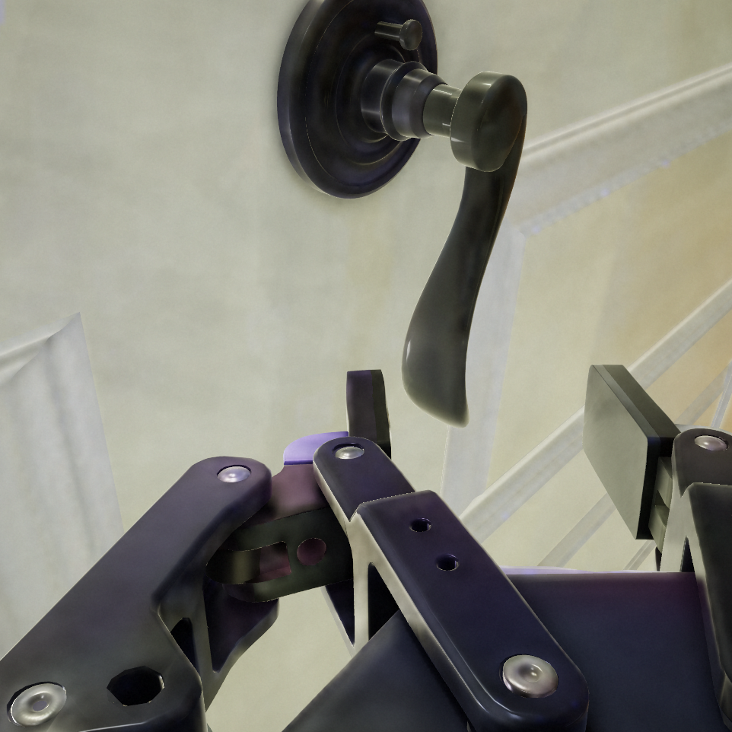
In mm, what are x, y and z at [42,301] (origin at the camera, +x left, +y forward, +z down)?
(77, 183, -15)

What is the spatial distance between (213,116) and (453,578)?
0.151 m

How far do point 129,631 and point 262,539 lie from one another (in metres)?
0.034

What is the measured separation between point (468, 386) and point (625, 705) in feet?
1.037

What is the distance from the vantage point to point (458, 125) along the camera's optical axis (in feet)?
0.657

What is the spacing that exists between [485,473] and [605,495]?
0.305m

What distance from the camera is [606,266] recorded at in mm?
448

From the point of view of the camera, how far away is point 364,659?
0.281 feet

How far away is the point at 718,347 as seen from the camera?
766 millimetres

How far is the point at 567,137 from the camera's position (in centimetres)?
36.0

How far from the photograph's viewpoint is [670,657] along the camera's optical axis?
8.4 cm

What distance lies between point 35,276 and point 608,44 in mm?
276

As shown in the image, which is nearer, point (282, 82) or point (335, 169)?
point (282, 82)

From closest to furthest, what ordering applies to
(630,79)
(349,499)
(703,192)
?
(349,499) → (630,79) → (703,192)

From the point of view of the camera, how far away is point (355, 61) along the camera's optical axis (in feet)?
0.714

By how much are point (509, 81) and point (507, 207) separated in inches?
5.89

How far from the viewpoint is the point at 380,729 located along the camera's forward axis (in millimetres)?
76

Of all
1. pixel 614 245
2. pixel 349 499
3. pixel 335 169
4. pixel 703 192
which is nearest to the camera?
pixel 349 499

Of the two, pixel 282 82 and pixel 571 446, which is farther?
pixel 571 446

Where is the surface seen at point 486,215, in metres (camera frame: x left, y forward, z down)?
(-0.034, 0.218, -0.043)

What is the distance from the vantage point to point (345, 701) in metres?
0.080

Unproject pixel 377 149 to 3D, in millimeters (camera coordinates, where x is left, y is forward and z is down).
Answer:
(-4, 240, -68)

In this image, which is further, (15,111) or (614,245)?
(614,245)
